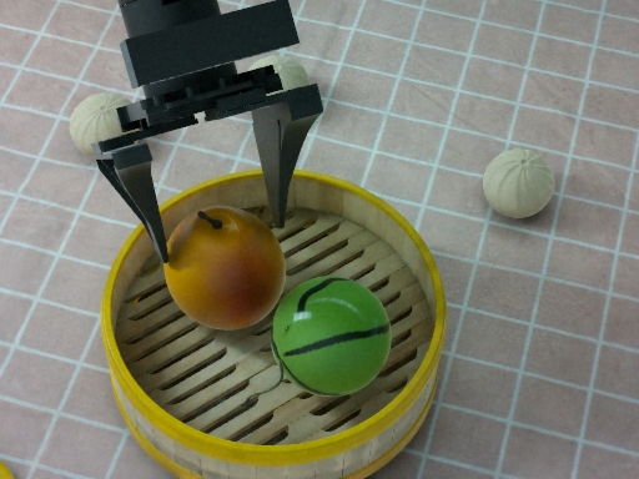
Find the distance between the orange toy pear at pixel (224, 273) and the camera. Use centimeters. roughly 83.3 cm
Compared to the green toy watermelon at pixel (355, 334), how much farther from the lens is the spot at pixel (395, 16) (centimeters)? roughly 28.7 cm
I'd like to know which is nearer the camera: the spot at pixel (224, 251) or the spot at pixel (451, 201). the spot at pixel (224, 251)
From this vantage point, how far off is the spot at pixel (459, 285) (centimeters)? roughly 94.8 cm
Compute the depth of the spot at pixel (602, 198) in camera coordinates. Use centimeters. roughly 99.5 cm
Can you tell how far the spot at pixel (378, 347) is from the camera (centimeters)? roughly 82.2 cm
